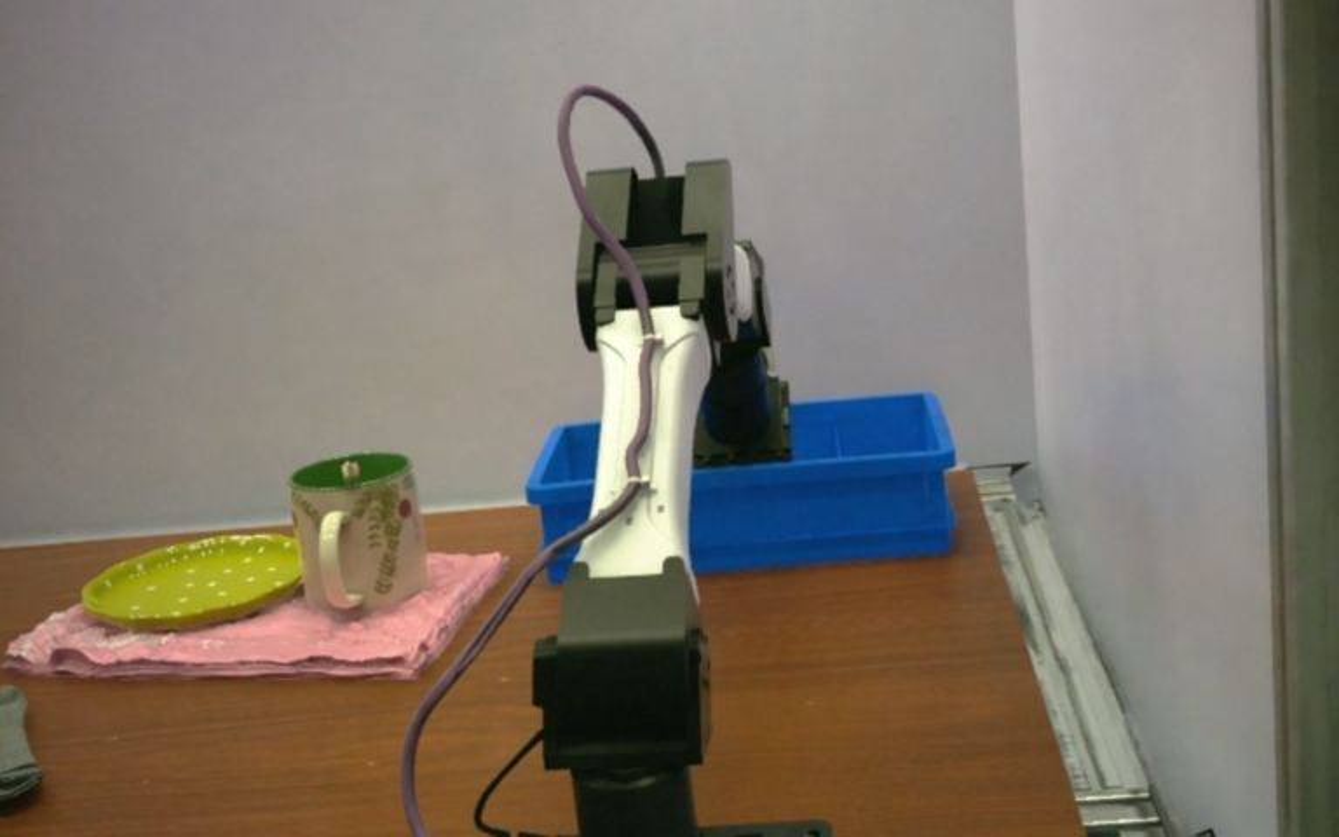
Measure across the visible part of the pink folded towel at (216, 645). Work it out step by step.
Real size ~ 35.7 cm
Endpoints: (23, 674), (473, 608)
Apparent size = sqrt((473 - 23)**2 + (674 - 608)**2) = 455 px
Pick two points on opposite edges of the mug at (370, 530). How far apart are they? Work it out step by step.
Real size ~ 10.3 cm
Endpoints: (296, 543), (423, 522)
Apparent size = sqrt((423 - 296)**2 + (543 - 522)**2) = 129 px
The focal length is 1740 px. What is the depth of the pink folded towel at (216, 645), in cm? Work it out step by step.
Distance = focal length * real size / apparent size = 1740 * 35.7 / 455 = 136.5 cm
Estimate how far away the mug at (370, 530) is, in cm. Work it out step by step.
Distance = focal length * real size / apparent size = 1740 * 10.3 / 129 = 138.9 cm
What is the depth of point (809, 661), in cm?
122.6
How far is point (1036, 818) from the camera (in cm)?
97.8
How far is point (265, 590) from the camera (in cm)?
145.9
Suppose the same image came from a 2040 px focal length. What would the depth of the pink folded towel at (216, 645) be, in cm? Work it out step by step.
Distance = focal length * real size / apparent size = 2040 * 35.7 / 455 = 160.1 cm
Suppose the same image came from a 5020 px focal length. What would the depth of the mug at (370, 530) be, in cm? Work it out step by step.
Distance = focal length * real size / apparent size = 5020 * 10.3 / 129 = 400.8 cm
